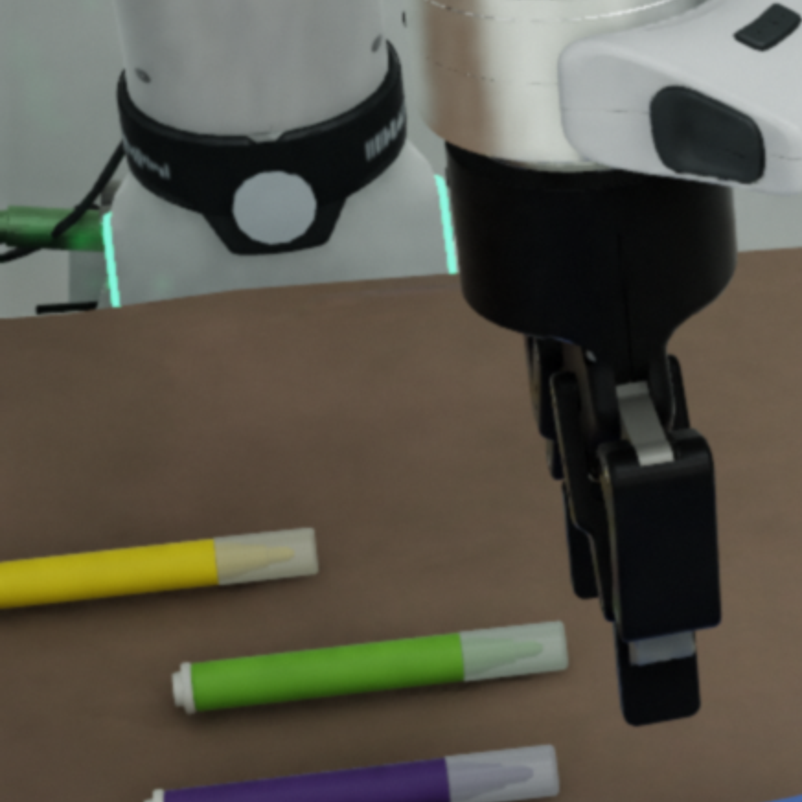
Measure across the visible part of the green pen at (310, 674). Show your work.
Real size ≈ 9.4 cm
Opposite edges: (173, 689), (461, 658)
Apparent size = √((461 - 173)² + (689 - 658)²) = 290 px
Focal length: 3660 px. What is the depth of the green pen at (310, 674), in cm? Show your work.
Distance = focal length × real size / apparent size = 3660 × 9.4 / 290 = 118.6 cm
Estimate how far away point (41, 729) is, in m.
1.200
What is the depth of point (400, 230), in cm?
156.1
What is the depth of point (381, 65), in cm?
153.0
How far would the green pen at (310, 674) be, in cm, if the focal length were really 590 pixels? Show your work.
Distance = focal length × real size / apparent size = 590 × 9.4 / 290 = 19.1 cm
